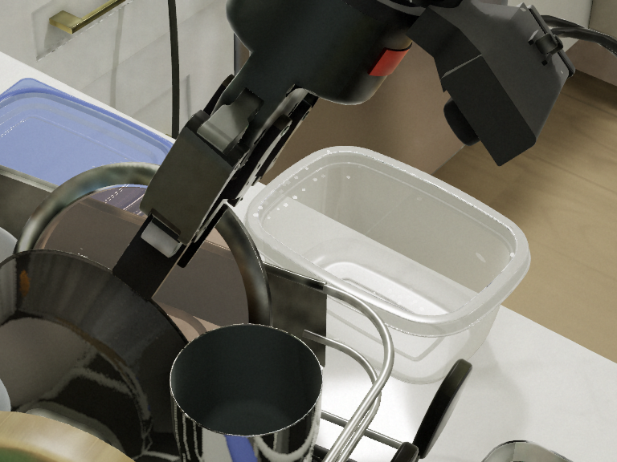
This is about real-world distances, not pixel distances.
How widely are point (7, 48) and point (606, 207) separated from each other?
4.299ft

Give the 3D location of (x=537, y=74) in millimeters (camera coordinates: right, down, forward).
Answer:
(96, -65, 658)

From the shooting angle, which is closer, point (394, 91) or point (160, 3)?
point (160, 3)

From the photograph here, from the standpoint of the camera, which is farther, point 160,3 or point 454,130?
point 160,3

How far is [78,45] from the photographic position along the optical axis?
1505mm

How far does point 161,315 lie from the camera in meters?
0.738

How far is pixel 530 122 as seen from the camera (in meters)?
0.605

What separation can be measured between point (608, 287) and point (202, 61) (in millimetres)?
908

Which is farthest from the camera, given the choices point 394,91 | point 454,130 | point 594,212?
point 594,212

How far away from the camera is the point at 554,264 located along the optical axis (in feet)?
7.853

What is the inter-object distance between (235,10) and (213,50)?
106.3 centimetres

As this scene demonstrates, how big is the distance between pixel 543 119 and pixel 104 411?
26.7 centimetres

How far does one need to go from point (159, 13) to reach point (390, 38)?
0.979 m

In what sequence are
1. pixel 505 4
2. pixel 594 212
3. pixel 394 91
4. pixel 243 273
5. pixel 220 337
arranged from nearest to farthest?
pixel 220 337 → pixel 243 273 → pixel 394 91 → pixel 505 4 → pixel 594 212

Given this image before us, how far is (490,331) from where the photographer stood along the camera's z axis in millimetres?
954

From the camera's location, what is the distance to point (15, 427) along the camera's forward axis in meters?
0.592

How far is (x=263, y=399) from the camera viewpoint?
0.754 m

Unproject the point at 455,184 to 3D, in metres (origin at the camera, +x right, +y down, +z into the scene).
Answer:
(0.236, -0.075, 2.532)

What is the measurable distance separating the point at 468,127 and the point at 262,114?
0.284ft

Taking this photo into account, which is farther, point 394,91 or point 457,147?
point 457,147

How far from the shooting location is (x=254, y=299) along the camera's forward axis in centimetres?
77.7

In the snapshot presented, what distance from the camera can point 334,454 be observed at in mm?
714

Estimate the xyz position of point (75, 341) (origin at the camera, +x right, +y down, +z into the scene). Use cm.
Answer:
(-10.9, 5.2, 73.9)
